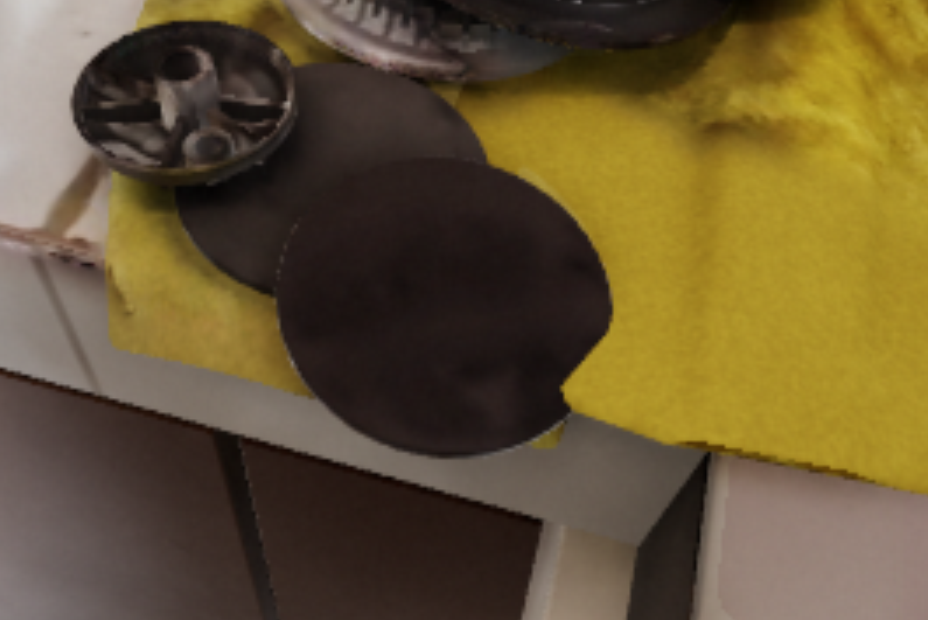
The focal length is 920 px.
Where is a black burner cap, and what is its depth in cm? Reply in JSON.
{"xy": [474, 355], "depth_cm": 19.6}
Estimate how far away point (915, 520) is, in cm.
18.9
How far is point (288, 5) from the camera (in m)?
0.254
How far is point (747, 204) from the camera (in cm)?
22.8
